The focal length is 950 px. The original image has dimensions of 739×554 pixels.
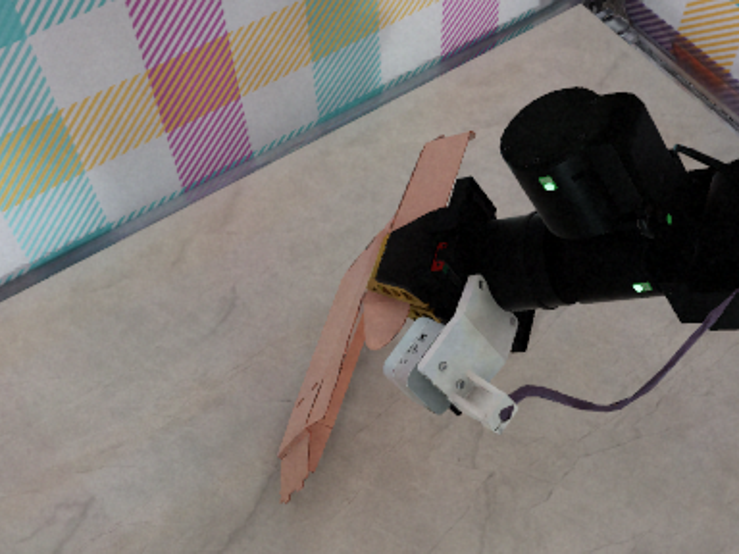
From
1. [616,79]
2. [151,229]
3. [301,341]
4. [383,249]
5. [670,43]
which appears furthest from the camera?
[670,43]

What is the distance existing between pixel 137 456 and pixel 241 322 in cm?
16.2

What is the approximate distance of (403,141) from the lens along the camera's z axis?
3.470 feet

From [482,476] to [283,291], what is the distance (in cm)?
27.1

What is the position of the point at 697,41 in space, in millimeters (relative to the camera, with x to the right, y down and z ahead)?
(401, -288, 1146)

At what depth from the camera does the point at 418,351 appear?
0.531 meters

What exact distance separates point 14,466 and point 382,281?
1.480ft

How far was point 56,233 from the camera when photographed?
3.215ft

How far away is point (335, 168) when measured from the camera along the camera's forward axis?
40.88 inches

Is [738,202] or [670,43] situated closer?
[738,202]

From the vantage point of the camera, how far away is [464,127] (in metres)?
1.067

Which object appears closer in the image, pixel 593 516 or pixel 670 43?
pixel 593 516

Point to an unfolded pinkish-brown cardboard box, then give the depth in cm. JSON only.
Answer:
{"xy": [341, 345], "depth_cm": 74.6}

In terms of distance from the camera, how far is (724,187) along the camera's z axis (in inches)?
18.94

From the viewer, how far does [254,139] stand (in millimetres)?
1053

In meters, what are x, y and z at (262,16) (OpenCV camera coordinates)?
(-0.104, -0.255, 0.931)

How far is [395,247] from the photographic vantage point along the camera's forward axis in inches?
23.66

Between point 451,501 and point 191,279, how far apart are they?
34.4 cm
